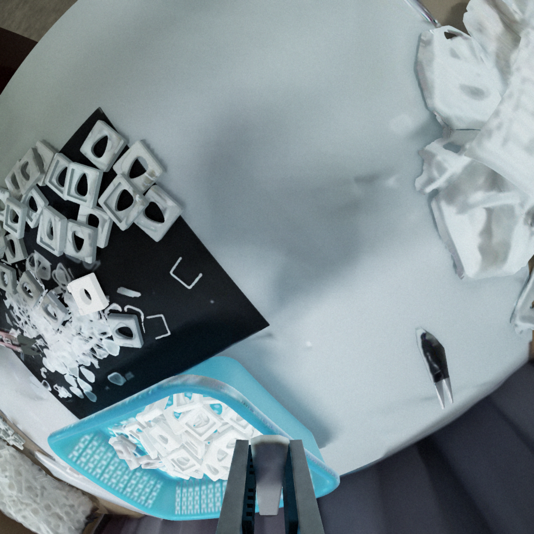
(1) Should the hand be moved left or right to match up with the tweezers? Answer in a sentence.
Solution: For alignment with the tweezers, the direction of travel is right.
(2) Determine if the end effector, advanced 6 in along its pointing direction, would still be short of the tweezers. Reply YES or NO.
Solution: NO
